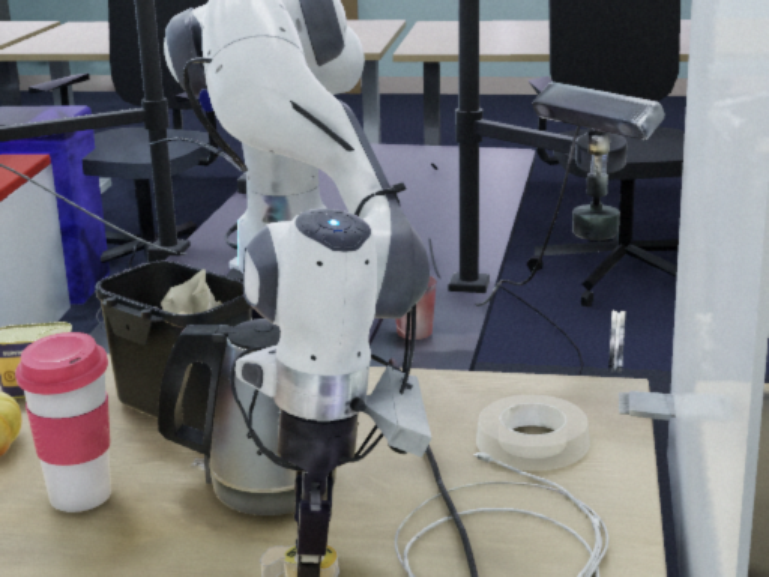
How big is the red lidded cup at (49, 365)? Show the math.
Actual size ≈ 9.6 cm
Endpoints: (15, 374), (106, 351)
Apparent size = √((106 - 15)² + (374 - 351)²) = 94 px
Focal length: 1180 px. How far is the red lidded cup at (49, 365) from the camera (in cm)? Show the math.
Distance = focal length × actual size / apparent size = 1180 × 9.6 / 94 = 120.5 cm
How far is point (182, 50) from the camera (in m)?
1.362
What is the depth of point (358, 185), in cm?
120.4
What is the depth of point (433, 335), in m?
1.810
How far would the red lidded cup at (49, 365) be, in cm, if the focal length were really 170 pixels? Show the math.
Distance = focal length × actual size / apparent size = 170 × 9.6 / 94 = 17.4 cm
